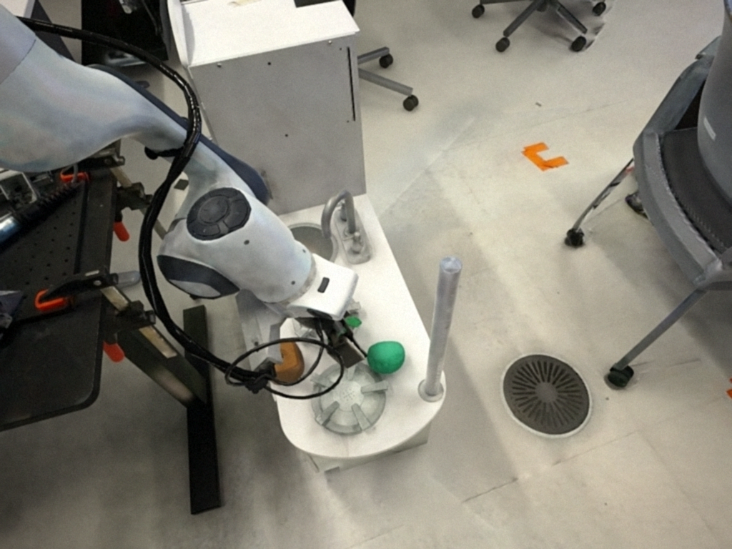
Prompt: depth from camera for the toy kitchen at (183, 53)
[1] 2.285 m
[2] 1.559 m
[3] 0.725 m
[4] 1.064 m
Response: 3

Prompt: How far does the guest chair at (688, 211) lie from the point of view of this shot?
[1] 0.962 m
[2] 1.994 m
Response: 1

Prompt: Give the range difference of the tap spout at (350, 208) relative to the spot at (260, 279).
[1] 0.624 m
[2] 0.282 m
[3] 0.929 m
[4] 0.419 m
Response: 4

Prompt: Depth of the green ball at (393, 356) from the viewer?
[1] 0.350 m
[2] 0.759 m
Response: 2

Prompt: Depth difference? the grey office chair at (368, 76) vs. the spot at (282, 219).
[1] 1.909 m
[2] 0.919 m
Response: 2

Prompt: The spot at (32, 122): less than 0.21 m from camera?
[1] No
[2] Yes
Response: 1

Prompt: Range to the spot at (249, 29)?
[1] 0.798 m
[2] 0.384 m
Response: 1

